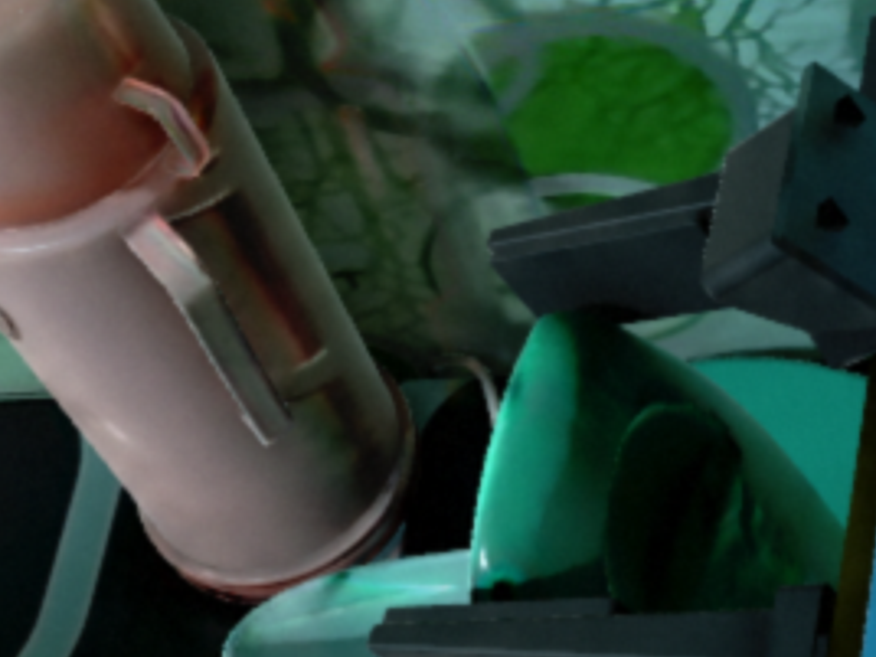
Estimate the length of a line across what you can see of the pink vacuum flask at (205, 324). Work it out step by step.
Actual size ≈ 10.1 cm
Edges: (63, 408), (318, 258)
Size in pixels = √((318 − 63)² + (408 − 258)²) = 296 px
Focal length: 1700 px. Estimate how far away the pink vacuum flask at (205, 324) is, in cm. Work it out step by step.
Distance = focal length × actual size / size in pixels = 1700 × 10.1 / 296 = 58.0 cm
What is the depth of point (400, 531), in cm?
67.4
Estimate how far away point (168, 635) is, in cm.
67.2
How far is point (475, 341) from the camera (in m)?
0.698
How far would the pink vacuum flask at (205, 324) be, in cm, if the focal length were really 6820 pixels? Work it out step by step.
Distance = focal length × actual size / size in pixels = 6820 × 10.1 / 296 = 232.7 cm
